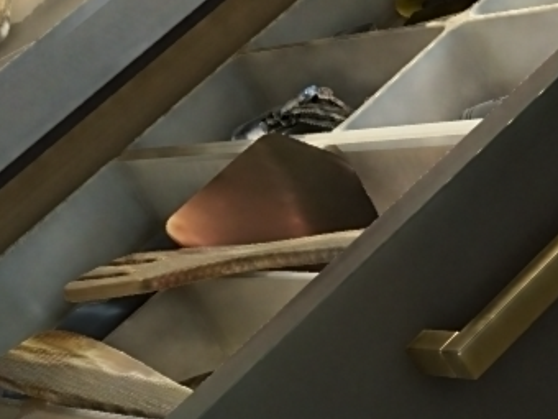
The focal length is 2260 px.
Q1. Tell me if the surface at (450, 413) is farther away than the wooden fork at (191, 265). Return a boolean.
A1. false

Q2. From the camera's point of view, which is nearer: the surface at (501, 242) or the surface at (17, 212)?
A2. the surface at (501, 242)

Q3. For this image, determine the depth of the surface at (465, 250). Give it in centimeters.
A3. 70.4cm

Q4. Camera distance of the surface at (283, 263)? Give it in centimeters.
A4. 92.9cm

